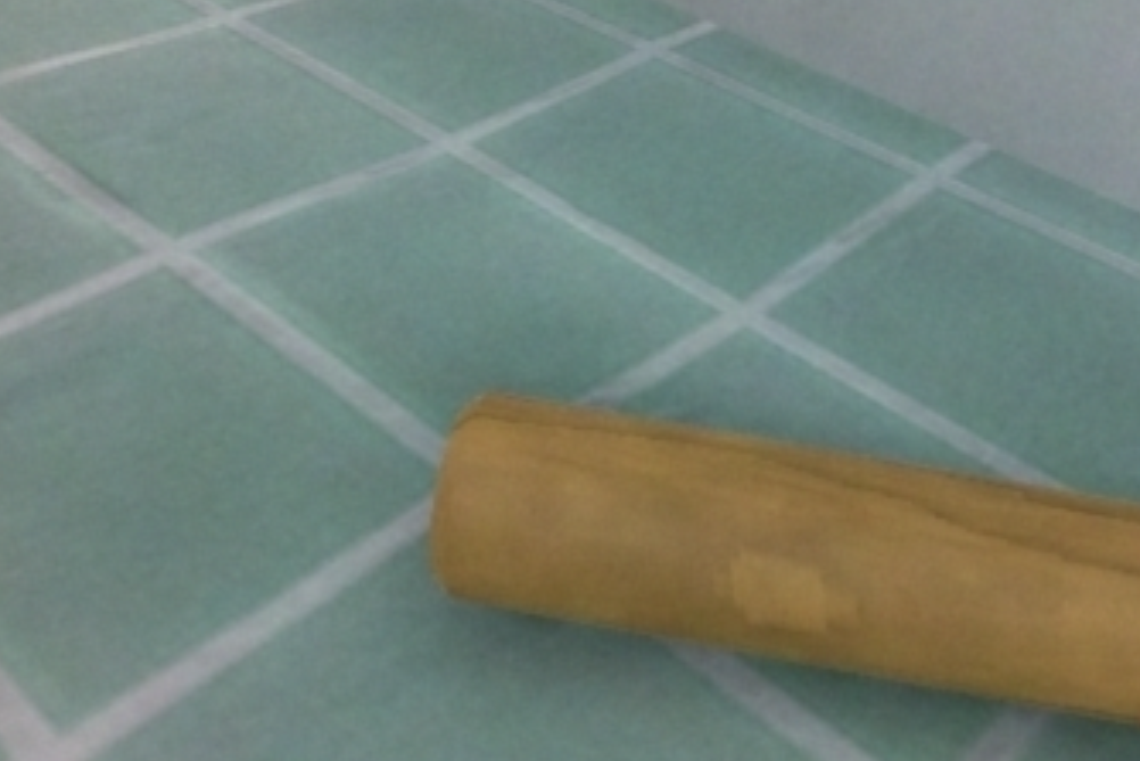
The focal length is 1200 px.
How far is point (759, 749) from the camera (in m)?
0.086
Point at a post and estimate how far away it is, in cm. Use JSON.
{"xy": [506, 523], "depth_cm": 8.3}
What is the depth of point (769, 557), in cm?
8.1
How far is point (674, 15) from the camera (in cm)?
18.3
